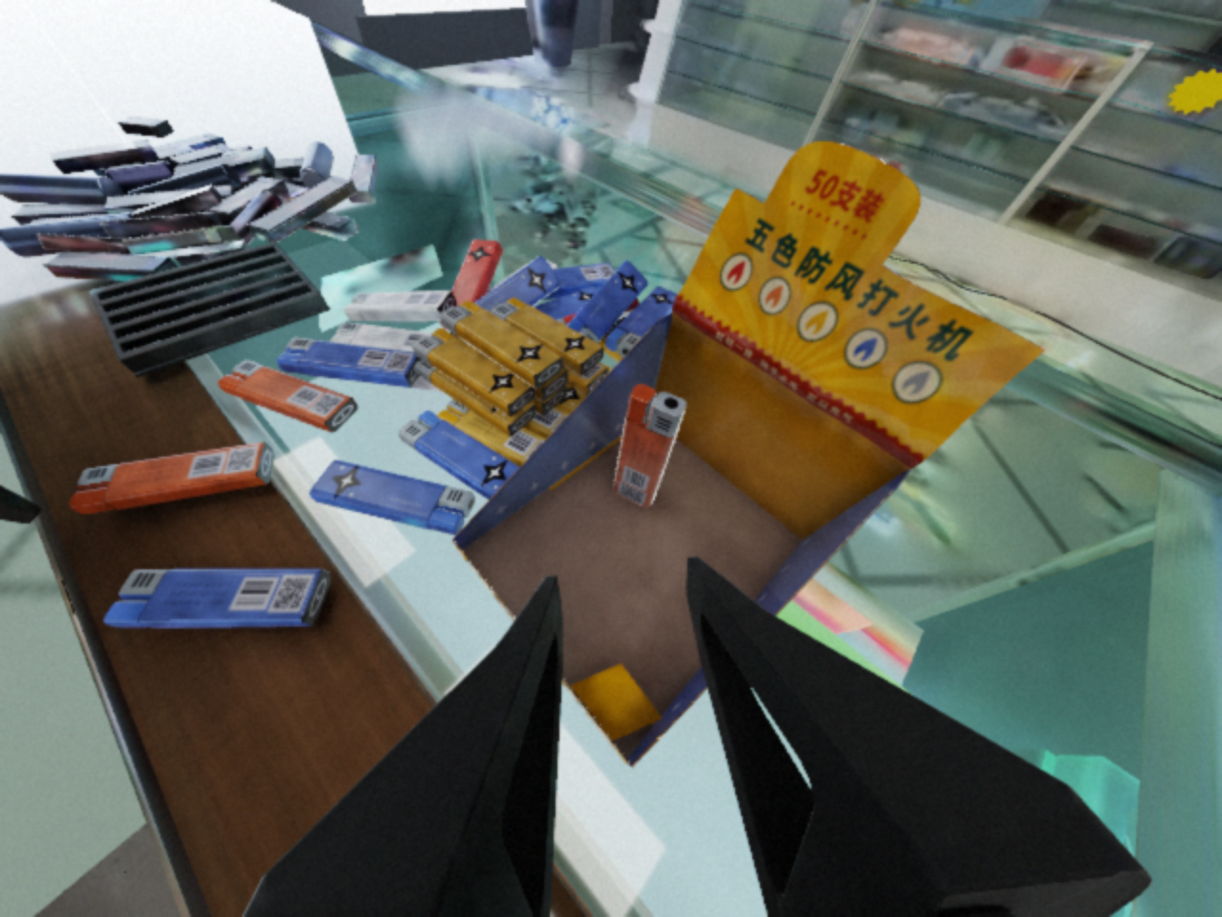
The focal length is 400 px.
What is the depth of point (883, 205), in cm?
14.7
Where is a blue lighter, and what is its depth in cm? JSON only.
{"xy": [346, 491], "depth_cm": 21.6}
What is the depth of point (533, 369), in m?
0.229
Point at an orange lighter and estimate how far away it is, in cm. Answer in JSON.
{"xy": [636, 486], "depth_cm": 22.3}
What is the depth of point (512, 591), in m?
0.203
